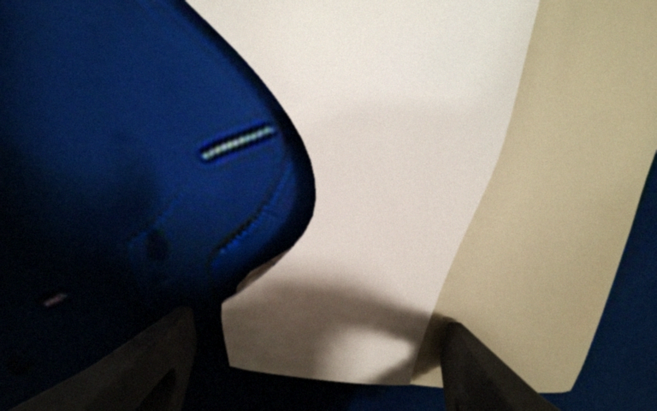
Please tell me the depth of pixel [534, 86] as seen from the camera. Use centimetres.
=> Around 8.2 centimetres.
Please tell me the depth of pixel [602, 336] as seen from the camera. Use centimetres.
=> Around 11.8 centimetres.
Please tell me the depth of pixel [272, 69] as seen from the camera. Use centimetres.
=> Around 8.0 centimetres.
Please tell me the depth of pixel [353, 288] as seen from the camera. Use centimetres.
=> Around 10.4 centimetres.
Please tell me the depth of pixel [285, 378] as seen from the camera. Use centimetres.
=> Around 12.9 centimetres.
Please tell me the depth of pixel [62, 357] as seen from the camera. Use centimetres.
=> Around 12.8 centimetres.
